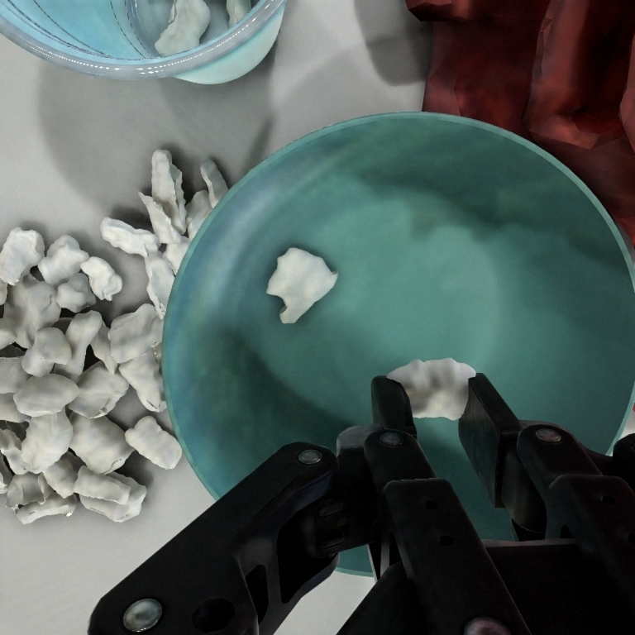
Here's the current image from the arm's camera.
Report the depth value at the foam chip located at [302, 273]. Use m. approximately 0.248 meters
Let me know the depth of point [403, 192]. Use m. approximately 0.243 meters
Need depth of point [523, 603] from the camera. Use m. approximately 0.083 meters
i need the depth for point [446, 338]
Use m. approximately 0.267 meters
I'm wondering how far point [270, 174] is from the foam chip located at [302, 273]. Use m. approximately 0.059 meters
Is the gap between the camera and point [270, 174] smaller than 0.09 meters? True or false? false
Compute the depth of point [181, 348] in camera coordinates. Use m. approximately 0.211 meters
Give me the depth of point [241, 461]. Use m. approximately 0.236 meters
